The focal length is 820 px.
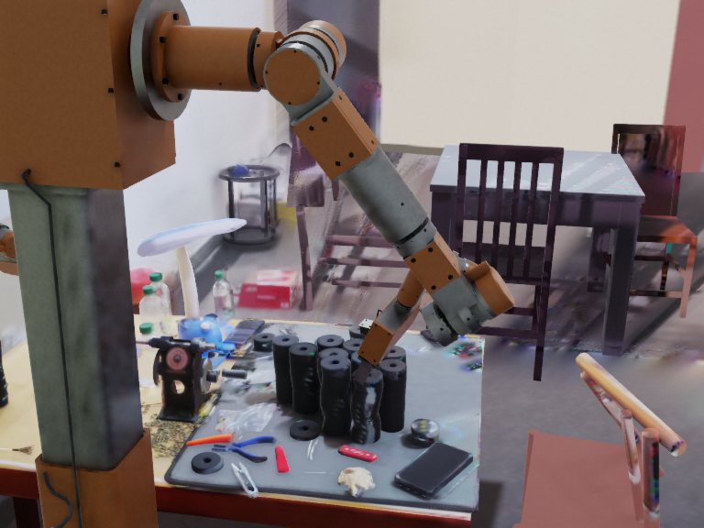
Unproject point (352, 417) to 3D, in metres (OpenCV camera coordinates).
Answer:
(0.001, 0.315, 1.688)

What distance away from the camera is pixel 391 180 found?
103.2cm

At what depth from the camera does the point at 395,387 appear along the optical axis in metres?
1.690

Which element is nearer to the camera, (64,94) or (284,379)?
(64,94)

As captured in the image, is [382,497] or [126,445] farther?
[382,497]

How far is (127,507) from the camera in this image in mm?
1313

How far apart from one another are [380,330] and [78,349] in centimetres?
51.4

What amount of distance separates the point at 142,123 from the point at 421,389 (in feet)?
3.376

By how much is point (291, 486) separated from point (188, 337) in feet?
2.026

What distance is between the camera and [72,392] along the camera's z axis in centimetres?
123.3

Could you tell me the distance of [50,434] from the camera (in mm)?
1268

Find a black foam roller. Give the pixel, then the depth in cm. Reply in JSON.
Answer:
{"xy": [303, 403], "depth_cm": 178.9}

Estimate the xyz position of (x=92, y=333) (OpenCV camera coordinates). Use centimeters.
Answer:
(-37.6, 10.0, 119.2)

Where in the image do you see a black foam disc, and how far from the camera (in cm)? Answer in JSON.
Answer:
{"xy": [214, 465], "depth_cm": 160.6}

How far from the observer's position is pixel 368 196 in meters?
1.032

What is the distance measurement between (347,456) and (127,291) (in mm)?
614

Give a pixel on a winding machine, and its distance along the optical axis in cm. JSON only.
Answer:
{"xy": [183, 367], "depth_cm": 177.2}

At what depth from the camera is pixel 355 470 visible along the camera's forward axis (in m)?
1.600

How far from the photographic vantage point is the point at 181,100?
3.667ft

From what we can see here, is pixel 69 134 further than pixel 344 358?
No
